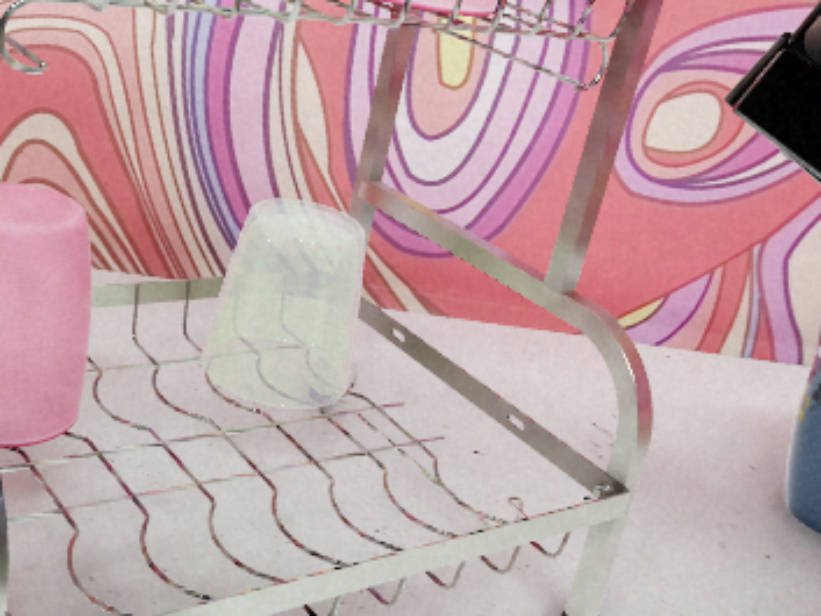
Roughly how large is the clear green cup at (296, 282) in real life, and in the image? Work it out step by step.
True span: about 11.1 cm
Endpoints: (266, 404), (316, 204)
Span in pixels = sqrt((316 - 266)^2 + (404 - 204)^2) = 206 px
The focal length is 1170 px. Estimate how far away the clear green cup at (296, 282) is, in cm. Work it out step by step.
Distance from the camera = focal length * true span / span in pixels = 1170 * 11.1 / 206 = 63.0 cm
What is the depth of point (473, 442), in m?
0.728
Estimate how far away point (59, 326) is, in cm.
51.3
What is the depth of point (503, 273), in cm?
59.2
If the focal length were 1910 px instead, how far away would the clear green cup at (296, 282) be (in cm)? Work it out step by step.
Distance from the camera = focal length * true span / span in pixels = 1910 * 11.1 / 206 = 102.9 cm
